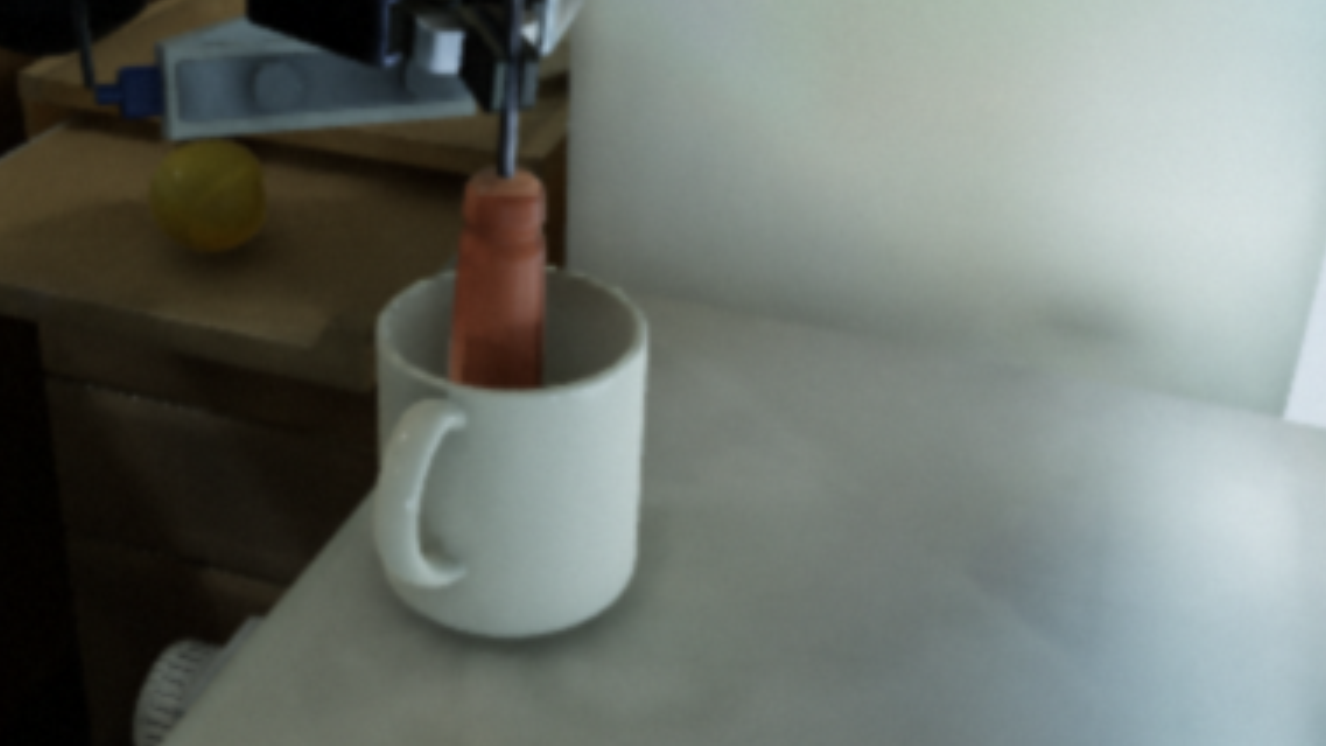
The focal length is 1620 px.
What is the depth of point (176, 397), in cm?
119.3
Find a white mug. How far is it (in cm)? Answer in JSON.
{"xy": [544, 471], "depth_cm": 52.0}
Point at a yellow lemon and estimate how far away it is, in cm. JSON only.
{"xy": [190, 187], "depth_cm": 95.0}
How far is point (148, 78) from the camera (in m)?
0.643
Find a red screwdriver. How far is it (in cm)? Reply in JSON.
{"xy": [481, 348], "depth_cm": 53.1}
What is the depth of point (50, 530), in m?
1.424
